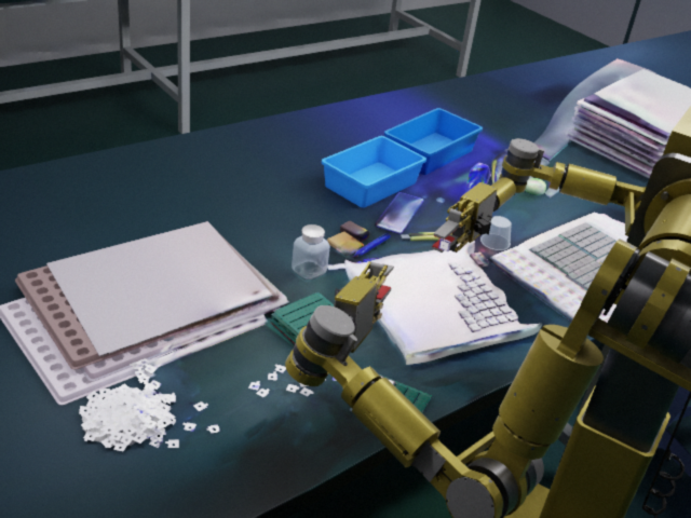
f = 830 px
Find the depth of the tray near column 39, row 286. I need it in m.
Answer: 1.66 m
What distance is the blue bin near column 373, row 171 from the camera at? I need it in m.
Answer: 2.28 m
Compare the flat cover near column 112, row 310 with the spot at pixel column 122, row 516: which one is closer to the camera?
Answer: The spot at pixel column 122, row 516
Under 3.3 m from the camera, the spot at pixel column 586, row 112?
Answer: Yes
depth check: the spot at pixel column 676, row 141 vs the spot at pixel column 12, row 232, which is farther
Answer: The spot at pixel column 12, row 232
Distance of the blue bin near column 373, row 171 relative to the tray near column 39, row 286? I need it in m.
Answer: 0.97 m
